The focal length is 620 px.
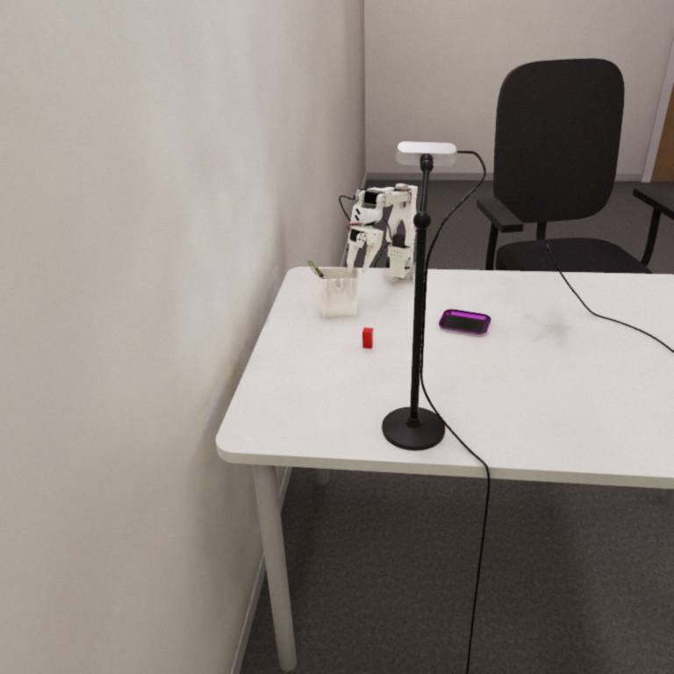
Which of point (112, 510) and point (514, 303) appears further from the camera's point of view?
point (514, 303)

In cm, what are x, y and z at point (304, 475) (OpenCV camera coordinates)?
(-10.4, 45.0, 201.6)

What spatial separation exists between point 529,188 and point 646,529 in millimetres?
1221

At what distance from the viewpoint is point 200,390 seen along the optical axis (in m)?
1.132

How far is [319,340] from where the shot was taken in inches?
53.12

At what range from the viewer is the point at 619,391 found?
1160 millimetres

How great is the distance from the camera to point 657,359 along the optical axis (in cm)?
124.8

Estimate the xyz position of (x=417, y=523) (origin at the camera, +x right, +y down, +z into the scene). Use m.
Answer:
(0.237, 0.551, 1.829)

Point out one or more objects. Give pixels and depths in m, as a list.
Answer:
- white container (339, 304): 1.419 m
- shallow container (481, 323): 1.389 m

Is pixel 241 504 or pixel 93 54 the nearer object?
pixel 93 54

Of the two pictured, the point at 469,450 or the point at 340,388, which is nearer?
the point at 469,450

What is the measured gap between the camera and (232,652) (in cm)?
140.8

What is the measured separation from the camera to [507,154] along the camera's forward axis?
222.2cm

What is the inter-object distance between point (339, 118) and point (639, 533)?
7.238 ft

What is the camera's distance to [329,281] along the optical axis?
138.5 centimetres

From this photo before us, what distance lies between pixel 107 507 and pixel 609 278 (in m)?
1.301

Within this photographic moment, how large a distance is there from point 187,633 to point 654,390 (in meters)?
0.963

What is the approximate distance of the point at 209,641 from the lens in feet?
4.055
